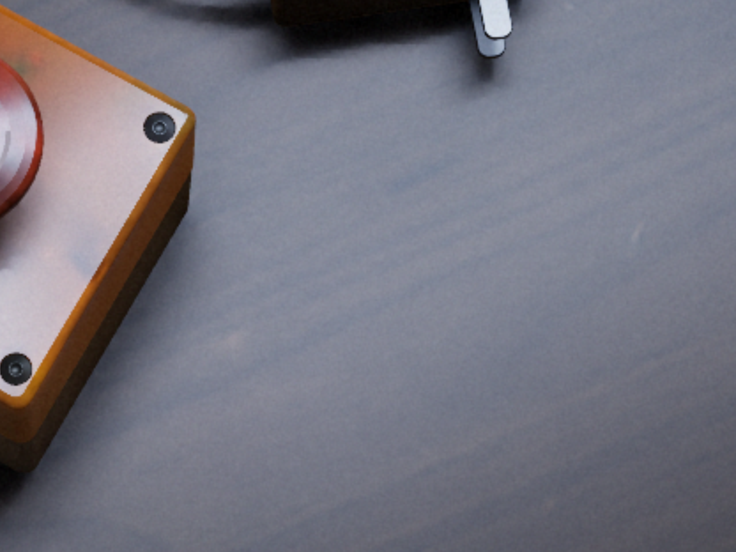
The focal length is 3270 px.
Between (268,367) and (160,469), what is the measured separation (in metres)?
0.032

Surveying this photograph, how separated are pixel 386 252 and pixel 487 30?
2.08 inches

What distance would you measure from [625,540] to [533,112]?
9.7cm

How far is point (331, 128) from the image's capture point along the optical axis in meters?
0.719

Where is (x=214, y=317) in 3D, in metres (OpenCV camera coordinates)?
(-0.033, 0.009, 0.706)

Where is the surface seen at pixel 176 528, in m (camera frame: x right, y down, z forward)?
(-0.041, 0.053, 0.693)

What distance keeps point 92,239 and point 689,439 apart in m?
0.146

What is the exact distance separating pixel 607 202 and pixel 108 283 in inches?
4.96

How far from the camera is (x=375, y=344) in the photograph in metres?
0.707

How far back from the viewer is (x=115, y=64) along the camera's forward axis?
2.357ft

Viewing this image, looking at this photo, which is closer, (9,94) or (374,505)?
(9,94)

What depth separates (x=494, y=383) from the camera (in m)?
0.707

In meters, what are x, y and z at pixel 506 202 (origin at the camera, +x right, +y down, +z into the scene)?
(0.030, -0.016, 0.717)

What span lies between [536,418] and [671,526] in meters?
0.037

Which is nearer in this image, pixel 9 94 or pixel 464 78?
pixel 9 94

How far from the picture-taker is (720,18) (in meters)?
0.732

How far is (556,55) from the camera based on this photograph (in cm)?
72.7

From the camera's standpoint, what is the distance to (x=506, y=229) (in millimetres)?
716

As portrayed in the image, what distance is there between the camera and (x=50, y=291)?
2.093ft

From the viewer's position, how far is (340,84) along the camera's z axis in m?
0.721
